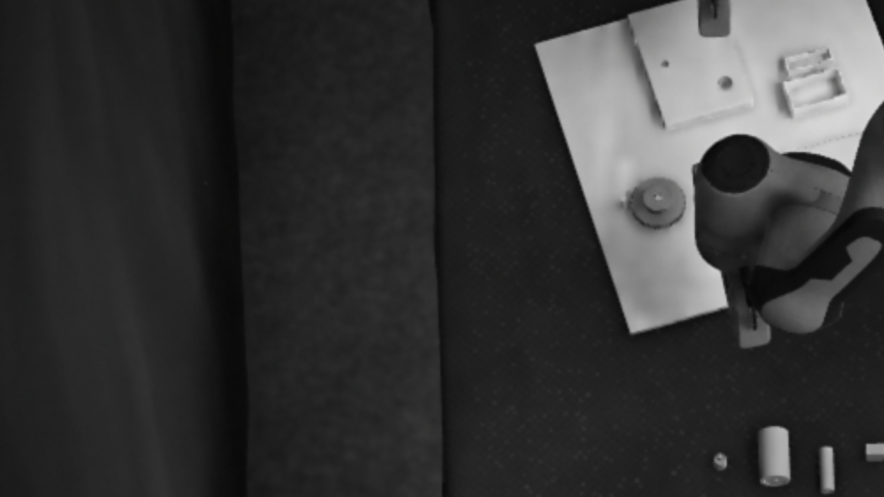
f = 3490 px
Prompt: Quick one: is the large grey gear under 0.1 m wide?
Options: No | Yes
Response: Yes

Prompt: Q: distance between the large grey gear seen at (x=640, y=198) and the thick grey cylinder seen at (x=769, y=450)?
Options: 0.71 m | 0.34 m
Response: 0.34 m

